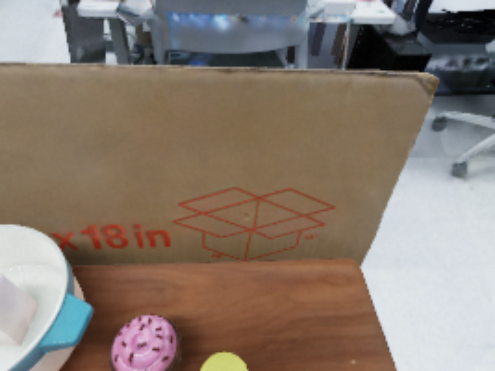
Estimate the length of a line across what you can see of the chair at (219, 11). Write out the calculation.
True size ≈ 58.3 cm
Opposite edges: (114, 9), (311, 14)
Size in the image = √((311 - 114)² + (14 - 9)²) = 197 px
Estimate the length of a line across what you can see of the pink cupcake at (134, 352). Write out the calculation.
True size ≈ 4.8 cm
Opposite edges: (109, 352), (181, 352)
Size in the image = 181 - 109 = 72 px
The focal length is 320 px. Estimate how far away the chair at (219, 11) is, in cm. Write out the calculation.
Distance from the camera = focal length × true size / size in the image = 320 × 58.3 / 197 = 94.7 cm
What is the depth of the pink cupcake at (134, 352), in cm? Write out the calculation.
Distance from the camera = focal length × true size / size in the image = 320 × 4.8 / 72 = 21.3 cm
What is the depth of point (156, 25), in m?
0.95
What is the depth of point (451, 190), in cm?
150.4
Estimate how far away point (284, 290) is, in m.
0.30
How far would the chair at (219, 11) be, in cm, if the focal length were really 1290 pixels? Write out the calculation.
Distance from the camera = focal length × true size / size in the image = 1290 × 58.3 / 197 = 381.8 cm
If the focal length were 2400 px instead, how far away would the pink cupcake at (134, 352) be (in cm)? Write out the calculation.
Distance from the camera = focal length × true size / size in the image = 2400 × 4.8 / 72 = 160.0 cm
